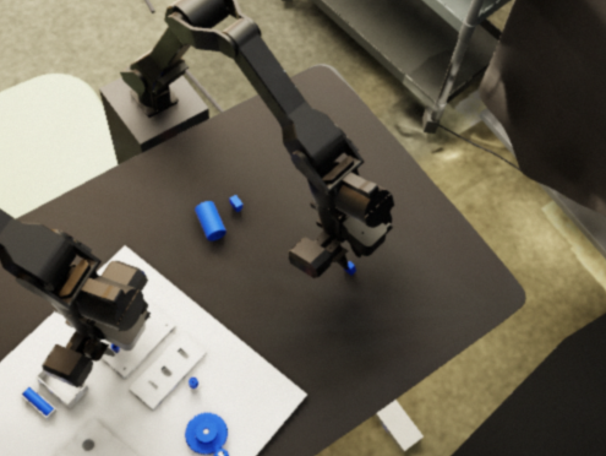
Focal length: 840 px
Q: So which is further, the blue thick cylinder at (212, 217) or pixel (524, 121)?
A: Pixel (524, 121)
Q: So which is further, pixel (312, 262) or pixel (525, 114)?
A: Pixel (525, 114)
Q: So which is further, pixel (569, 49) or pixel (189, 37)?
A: Pixel (569, 49)
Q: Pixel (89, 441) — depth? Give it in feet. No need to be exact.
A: 4 feet
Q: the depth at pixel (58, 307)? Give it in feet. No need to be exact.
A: 4 feet
